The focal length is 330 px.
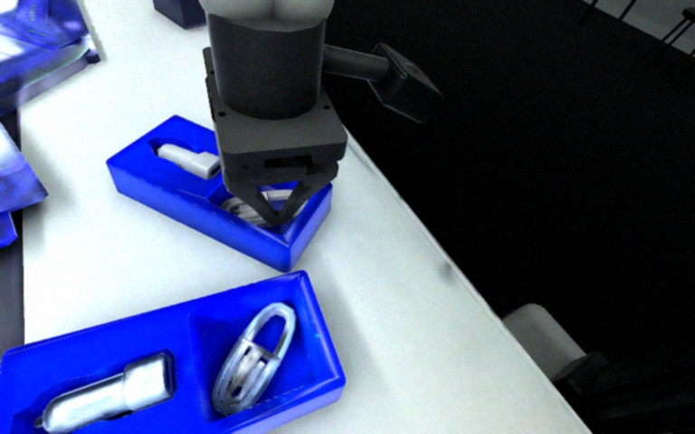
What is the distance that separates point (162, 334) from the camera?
186 millimetres

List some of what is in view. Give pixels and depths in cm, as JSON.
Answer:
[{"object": "blue tray", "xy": [190, 203], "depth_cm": 24.5}, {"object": "white cable", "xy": [248, 380], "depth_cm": 19.5}]

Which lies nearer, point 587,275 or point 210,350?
point 210,350

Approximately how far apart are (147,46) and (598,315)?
1452mm

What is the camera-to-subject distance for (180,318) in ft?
0.63

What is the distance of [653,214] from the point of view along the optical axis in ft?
5.09

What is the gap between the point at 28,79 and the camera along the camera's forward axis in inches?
12.84

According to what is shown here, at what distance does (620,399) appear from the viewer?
0.62 meters

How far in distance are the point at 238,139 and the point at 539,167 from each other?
5.875 feet

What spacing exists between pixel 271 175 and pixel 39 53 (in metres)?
0.36

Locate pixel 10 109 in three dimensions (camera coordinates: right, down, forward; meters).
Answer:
(-0.316, -0.101, 0.311)

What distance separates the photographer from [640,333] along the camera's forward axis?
1.13m

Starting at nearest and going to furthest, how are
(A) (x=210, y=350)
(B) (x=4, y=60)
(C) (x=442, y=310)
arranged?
(A) (x=210, y=350) → (C) (x=442, y=310) → (B) (x=4, y=60)

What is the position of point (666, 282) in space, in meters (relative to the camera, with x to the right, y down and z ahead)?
(1.249, 0.257, 1.300)

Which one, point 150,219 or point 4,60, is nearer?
point 150,219

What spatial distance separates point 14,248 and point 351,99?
1642 millimetres

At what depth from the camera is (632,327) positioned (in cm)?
114.2

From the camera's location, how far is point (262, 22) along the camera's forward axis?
0.14 m
